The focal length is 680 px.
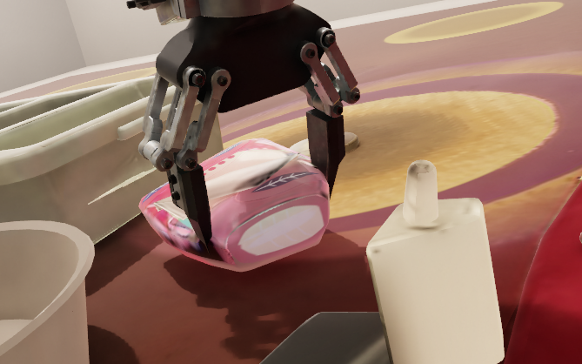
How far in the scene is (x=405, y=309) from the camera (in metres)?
0.190

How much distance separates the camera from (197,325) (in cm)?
36.9

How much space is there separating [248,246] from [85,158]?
0.206m

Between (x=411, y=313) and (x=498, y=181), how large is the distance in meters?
0.302

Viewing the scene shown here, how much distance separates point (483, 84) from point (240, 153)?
0.420 metres

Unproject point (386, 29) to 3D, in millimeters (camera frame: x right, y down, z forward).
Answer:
(218, -348, 1549)

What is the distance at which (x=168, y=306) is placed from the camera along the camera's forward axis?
1.316 ft

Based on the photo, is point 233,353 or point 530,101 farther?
point 530,101

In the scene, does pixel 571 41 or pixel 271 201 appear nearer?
pixel 271 201

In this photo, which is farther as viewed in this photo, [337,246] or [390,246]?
[337,246]

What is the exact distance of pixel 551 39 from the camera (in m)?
0.944

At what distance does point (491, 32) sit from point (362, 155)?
2.071 feet

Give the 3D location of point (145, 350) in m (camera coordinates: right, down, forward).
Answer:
(-0.076, 0.088, 0.356)

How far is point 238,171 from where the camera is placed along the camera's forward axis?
39.9 cm

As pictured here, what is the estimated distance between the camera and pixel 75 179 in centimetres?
50.6

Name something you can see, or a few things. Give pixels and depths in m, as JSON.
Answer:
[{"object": "pink tissue pack", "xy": [282, 212], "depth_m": 0.372}, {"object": "white charger", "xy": [427, 335], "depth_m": 0.193}]

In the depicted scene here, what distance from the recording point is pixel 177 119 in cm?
32.6

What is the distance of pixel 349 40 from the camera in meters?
1.504
